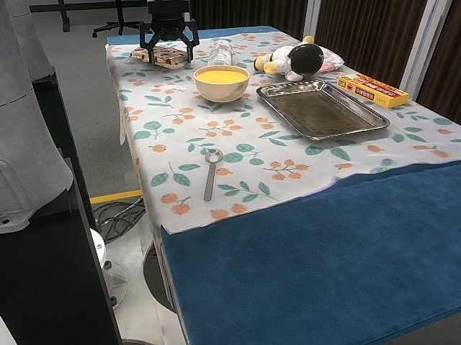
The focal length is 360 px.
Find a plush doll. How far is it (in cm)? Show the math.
Position in the image: (285, 57)
Endpoints: (267, 73), (322, 50)
Span in the image = sqrt((322 - 267)**2 + (73 - 50)**2) = 60 px
Real span ~ 13.7 cm
Distance = focal length * real span / span in the image = 360 * 13.7 / 60 = 82.2 cm
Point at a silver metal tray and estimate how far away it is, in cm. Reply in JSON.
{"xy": [330, 115], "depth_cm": 71.6}
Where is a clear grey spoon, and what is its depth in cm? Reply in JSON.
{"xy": [207, 155], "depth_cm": 58.4}
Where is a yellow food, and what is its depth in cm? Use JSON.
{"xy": [214, 73], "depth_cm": 78.4}
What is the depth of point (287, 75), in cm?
87.0
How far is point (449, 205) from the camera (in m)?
0.493
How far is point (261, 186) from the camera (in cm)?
52.3
